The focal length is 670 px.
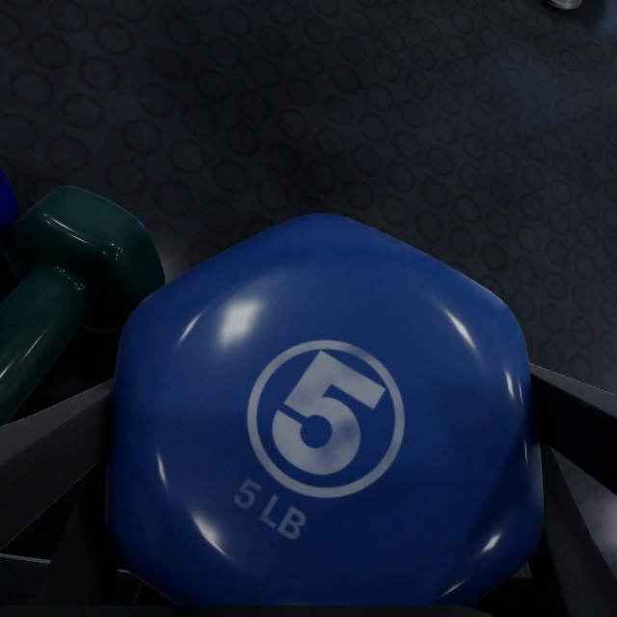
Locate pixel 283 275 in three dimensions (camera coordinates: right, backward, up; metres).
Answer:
(-0.004, -0.109, 0.005)

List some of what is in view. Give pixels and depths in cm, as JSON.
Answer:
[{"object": "blue dumbbell", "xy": [234, 384], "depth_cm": 10.4}]

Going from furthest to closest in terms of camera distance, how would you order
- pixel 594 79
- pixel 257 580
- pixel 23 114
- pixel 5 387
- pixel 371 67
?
1. pixel 594 79
2. pixel 371 67
3. pixel 23 114
4. pixel 5 387
5. pixel 257 580

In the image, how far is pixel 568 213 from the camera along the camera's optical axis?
0.644 metres

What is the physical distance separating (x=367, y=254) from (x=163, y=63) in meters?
0.443

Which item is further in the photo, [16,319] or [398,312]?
[16,319]

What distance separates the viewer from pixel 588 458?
0.299ft

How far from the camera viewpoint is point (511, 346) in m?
0.109

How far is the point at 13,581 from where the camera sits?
32.9cm

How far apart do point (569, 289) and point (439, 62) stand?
0.799 feet

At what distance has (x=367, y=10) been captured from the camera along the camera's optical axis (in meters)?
0.611

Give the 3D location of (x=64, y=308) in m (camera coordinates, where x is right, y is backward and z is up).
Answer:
(-0.126, -0.346, 0.000)

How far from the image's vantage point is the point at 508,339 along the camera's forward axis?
10.9cm

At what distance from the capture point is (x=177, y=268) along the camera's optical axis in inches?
18.01

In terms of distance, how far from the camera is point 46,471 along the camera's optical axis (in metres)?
0.086

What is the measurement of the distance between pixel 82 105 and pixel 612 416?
0.453 m

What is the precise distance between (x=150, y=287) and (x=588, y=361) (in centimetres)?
40.6

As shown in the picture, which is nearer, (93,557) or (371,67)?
(93,557)
